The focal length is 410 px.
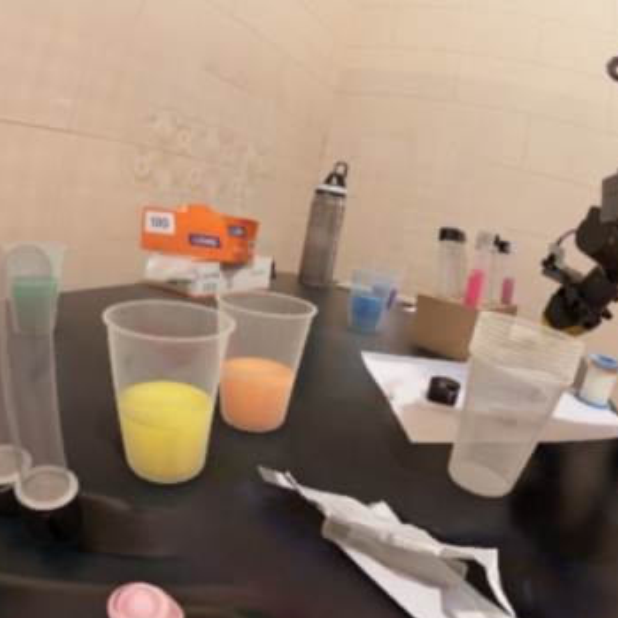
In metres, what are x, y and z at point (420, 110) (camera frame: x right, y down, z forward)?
(0.333, -0.627, 1.151)

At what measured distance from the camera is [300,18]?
990 millimetres

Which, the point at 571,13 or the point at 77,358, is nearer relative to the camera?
the point at 77,358

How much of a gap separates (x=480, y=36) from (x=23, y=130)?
1.253m

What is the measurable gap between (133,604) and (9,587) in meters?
0.061

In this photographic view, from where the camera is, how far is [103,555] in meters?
0.141

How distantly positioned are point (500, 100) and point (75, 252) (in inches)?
46.37

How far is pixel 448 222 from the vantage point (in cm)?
115.5

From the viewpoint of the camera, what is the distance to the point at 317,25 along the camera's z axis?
1.069 metres

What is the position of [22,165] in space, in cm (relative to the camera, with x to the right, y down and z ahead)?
(-46.9, -23.1, 52.7)

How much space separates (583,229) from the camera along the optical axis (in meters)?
0.446

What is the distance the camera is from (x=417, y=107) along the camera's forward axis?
1.155 m

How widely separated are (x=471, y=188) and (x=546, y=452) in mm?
992

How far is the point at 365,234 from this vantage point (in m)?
1.284

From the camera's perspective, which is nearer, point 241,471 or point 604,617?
point 604,617

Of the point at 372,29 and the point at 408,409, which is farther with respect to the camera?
the point at 372,29

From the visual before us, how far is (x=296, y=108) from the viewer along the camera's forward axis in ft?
3.700

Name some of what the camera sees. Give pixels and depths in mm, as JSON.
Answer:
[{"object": "orange carton", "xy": [192, 229], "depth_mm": 631}, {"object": "spool", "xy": [601, 374], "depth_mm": 400}, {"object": "white wrapper", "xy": [425, 597], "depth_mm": 140}]
